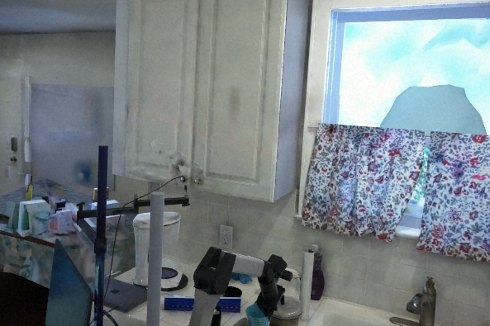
Q: Camera-to-tall gray tube at column 307, row 263 range?
A: Close to 1.80 m.
Q: What's the floral curtain at column 363, row 165's width?
A: Roughly 0.42 m.
Q: What distance is the faucet from the camera at?
A: 1.73 m or so.
